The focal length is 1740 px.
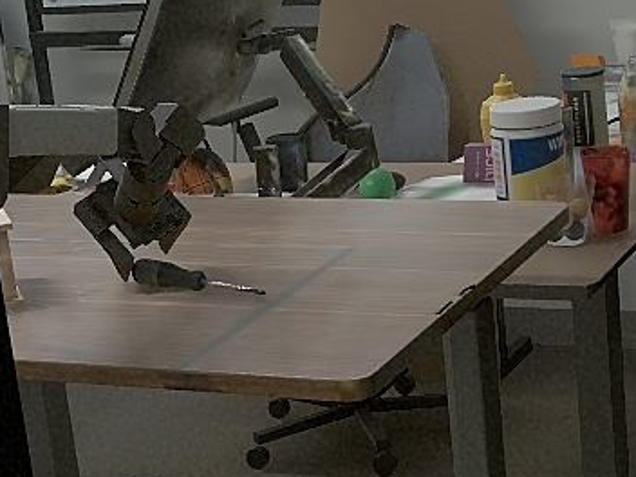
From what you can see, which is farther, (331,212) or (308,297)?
(331,212)

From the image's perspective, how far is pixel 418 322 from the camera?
2005 millimetres

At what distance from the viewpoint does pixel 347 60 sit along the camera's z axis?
4.18 m

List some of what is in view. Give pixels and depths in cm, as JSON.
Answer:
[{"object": "red cup", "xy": [607, 196], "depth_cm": 274.8}, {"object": "white wipes canister", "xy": [533, 129], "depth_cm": 276.7}]

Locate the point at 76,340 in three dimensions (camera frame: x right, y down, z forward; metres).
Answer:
(-0.287, 0.121, 2.077)

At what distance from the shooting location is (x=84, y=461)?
13.404 feet

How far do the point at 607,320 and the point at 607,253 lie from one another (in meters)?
0.25

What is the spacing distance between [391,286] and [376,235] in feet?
0.82

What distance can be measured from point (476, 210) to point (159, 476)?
1688 mm

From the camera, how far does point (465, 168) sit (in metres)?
3.19

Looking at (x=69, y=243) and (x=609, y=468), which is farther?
(x=609, y=468)

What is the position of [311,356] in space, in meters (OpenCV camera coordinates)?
(-0.007, 0.131, 1.926)

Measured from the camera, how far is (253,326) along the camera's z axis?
2.06 metres

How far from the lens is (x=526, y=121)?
2.76 metres

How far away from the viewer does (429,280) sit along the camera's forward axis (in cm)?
216.2

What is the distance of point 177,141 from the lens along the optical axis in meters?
2.17

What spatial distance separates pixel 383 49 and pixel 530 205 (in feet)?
5.36

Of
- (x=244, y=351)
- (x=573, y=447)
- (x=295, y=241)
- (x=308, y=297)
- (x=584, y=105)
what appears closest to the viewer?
(x=244, y=351)
